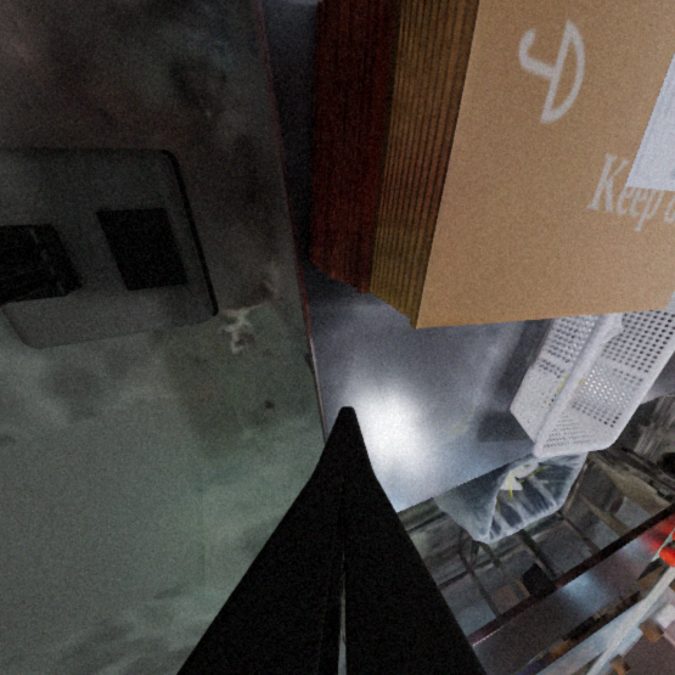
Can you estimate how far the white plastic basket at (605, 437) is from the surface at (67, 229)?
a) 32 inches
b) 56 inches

b

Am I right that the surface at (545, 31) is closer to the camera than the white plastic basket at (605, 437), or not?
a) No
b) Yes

b

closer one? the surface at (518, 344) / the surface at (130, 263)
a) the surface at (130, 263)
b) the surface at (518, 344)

b

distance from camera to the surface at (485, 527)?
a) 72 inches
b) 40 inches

b

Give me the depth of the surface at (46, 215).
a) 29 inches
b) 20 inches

a

